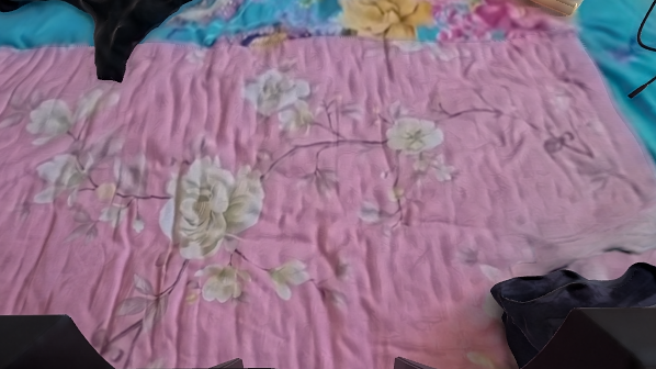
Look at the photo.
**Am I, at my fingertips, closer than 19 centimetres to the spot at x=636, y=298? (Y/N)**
N.

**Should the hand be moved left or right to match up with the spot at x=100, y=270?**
Confirmed: left.

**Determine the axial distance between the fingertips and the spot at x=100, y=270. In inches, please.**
Approx. 9.5 inches.

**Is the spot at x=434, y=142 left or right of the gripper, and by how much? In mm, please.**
It's 191 millimetres right.

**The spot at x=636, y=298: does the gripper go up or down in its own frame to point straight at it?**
Go down.

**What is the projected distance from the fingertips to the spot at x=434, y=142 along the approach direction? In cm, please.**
About 38.9 centimetres.

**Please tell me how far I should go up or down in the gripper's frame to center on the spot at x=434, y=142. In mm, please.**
Move the gripper 35 millimetres up.

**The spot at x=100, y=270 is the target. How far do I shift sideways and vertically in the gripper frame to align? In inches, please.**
Shift 11.5 inches left and 4.5 inches down.

